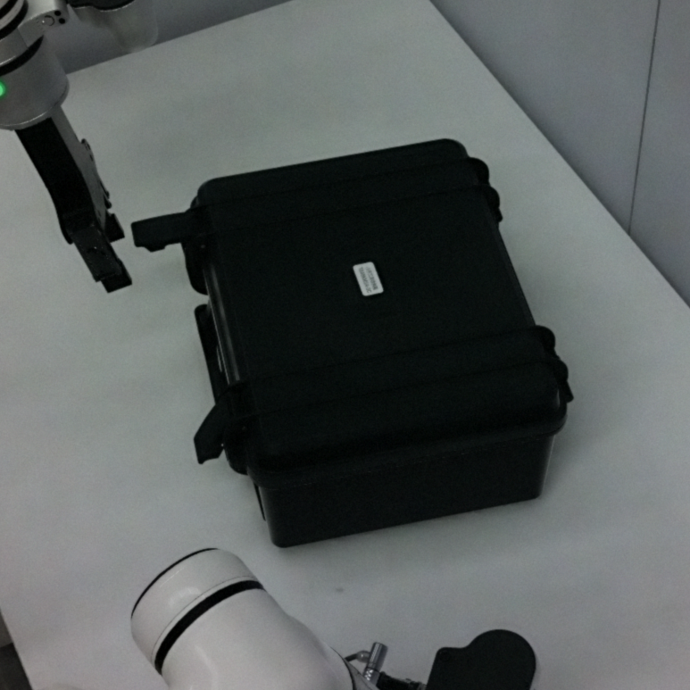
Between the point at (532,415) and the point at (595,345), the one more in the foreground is the point at (532,415).
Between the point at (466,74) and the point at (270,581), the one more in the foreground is the point at (270,581).
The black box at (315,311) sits 4.0 feet from the camera.
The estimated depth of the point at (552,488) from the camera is 4.1 feet.
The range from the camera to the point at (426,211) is 4.1 feet.
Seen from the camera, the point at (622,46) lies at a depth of 4.4 feet.
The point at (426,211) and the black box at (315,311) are 0.4 feet apart.
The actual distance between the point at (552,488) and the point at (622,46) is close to 1.2 feet.
